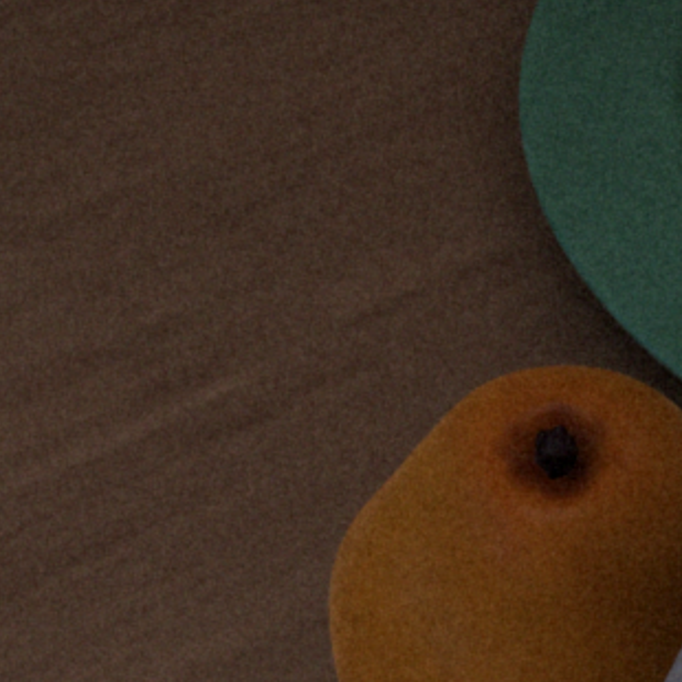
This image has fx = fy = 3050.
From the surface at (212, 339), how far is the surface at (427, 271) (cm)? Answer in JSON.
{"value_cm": 4.3}
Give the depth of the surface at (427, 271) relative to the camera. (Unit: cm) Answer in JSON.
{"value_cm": 57.4}
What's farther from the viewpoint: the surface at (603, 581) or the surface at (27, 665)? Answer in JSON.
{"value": "surface at (27, 665)"}
